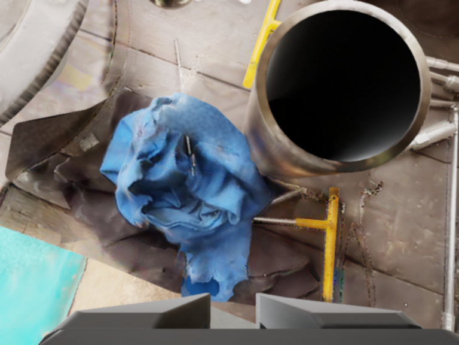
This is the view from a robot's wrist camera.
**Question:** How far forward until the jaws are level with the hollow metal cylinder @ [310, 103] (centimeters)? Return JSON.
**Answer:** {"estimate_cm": 14.8}

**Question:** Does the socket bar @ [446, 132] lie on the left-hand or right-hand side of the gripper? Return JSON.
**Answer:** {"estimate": "right"}

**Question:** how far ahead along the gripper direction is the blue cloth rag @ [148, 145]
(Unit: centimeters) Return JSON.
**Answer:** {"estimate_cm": 8.3}

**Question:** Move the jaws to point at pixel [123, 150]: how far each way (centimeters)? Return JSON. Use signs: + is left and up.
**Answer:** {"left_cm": 10.3, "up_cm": 8.6}

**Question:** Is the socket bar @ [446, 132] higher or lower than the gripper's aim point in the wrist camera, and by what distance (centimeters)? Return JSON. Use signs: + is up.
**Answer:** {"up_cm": 10.7}

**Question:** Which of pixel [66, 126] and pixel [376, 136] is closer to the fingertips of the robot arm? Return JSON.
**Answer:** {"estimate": "pixel [376, 136]"}

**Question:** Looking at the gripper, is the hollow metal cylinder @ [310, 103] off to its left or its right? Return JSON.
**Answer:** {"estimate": "right"}

